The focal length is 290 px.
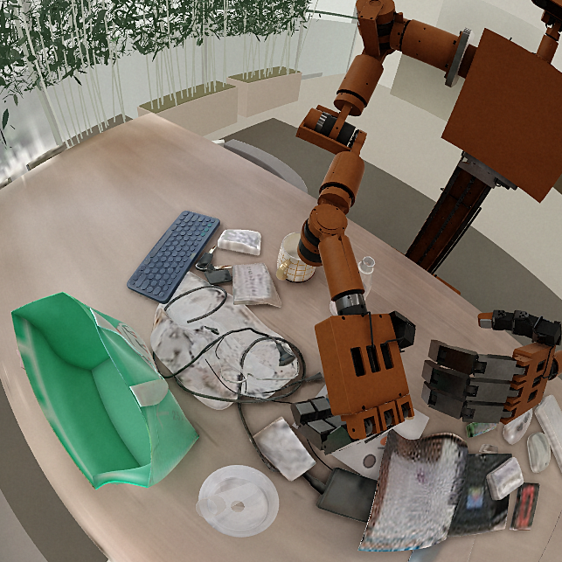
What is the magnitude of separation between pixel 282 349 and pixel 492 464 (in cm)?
54.2

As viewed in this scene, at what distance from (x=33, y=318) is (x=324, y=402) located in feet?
1.549

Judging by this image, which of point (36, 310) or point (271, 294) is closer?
point (36, 310)

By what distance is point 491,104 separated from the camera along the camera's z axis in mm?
412

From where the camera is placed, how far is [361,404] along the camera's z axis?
1.028 feet

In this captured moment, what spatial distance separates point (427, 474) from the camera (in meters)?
0.416

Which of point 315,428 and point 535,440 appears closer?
point 315,428

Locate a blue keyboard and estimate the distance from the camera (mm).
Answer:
[187, 232], 693 mm

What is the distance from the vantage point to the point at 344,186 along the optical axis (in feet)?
1.650

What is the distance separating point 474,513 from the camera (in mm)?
355

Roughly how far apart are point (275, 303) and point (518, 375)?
48.1cm

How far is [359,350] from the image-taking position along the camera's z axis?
362 mm

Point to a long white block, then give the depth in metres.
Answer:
(546,414), 0.452 metres

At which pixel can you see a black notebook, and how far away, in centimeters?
[465, 526], 34.1 centimeters

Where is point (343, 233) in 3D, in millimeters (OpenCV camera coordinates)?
(96, -73, 436)

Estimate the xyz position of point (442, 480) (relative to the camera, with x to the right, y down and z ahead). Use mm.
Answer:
(310, 393, 405)

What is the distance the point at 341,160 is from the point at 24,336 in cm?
62.5

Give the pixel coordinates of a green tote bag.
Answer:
(86, 385)

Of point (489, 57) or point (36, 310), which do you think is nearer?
point (36, 310)

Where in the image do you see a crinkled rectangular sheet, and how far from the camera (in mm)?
[436, 462], 428 mm

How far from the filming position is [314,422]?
387 mm

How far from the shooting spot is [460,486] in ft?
1.292
